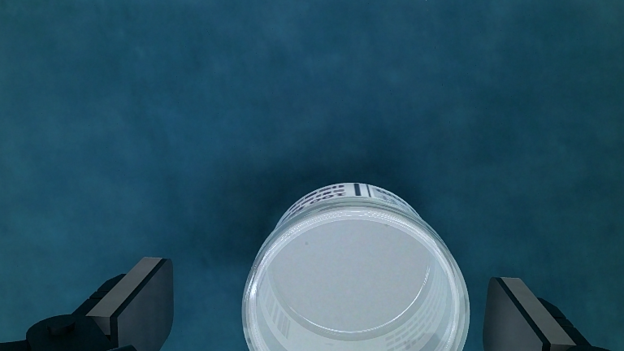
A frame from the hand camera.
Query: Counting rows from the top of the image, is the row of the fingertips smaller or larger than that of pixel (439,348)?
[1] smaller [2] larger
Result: 1
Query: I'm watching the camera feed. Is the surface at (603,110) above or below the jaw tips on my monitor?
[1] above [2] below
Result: 1
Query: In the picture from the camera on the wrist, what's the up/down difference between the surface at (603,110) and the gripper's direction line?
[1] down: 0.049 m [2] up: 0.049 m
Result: 2
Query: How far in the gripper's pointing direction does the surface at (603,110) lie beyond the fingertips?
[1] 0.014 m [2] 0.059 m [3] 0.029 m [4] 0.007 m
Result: 3
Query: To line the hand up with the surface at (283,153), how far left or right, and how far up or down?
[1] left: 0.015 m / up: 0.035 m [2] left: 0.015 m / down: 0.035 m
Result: 1
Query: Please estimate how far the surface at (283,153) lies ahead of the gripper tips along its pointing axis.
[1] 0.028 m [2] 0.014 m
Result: 1
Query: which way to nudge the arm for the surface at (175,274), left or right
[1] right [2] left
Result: 2
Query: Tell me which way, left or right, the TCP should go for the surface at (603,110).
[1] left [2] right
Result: 2
